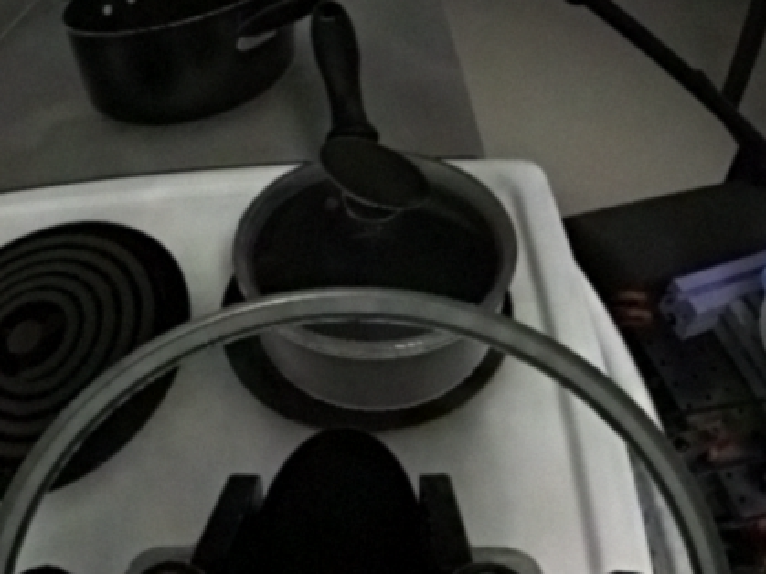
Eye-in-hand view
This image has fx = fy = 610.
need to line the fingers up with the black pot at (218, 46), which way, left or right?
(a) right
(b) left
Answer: b
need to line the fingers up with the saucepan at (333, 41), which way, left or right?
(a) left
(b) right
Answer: a
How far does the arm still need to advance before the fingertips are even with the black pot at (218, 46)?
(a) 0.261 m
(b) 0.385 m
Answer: b
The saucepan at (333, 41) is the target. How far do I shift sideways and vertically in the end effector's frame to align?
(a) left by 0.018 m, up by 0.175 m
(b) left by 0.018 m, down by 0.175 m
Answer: a
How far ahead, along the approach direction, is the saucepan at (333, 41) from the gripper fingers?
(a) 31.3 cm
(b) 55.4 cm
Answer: a
